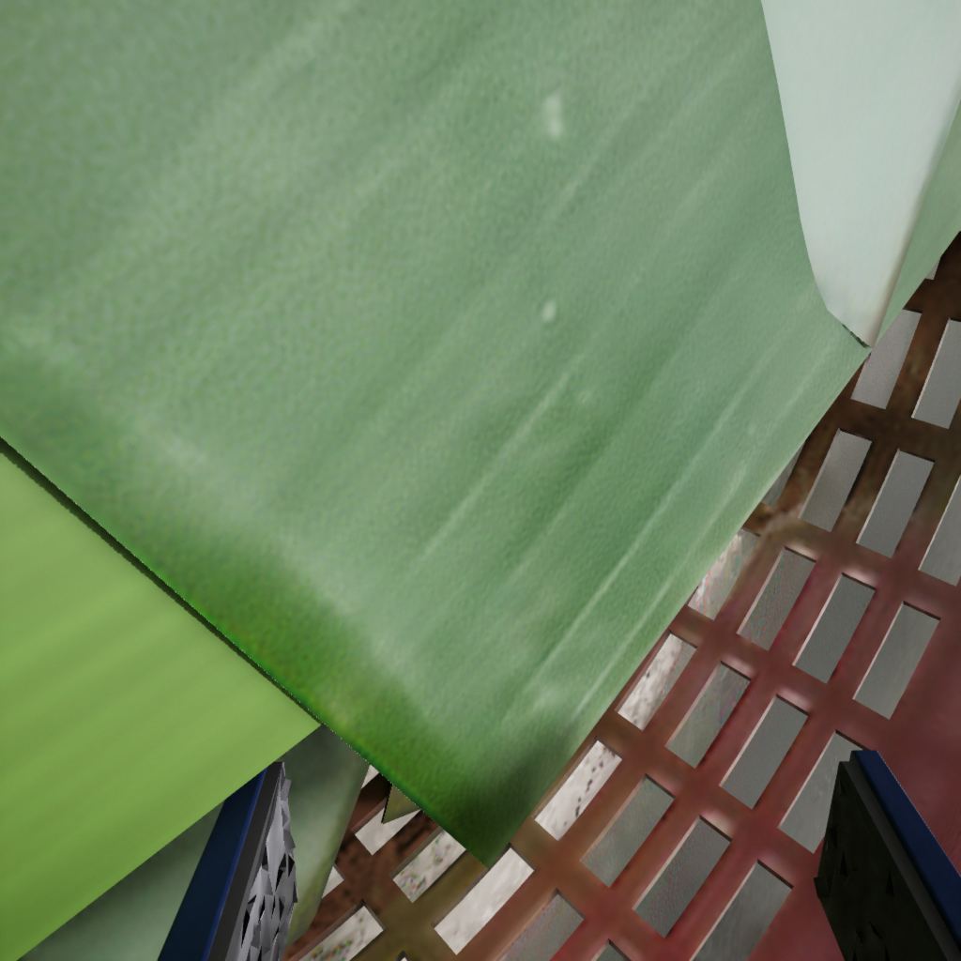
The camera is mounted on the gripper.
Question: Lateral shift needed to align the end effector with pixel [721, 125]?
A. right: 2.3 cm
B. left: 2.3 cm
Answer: A. right: 2.3 cm

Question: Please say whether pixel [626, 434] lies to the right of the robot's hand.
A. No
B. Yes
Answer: B. Yes

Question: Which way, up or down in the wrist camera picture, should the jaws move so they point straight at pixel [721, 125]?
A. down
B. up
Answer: B. up

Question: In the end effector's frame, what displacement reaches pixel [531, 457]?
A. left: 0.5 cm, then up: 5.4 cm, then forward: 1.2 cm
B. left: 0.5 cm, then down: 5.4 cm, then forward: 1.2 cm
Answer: A. left: 0.5 cm, then up: 5.4 cm, then forward: 1.2 cm

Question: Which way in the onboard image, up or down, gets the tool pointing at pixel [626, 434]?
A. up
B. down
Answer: A. up

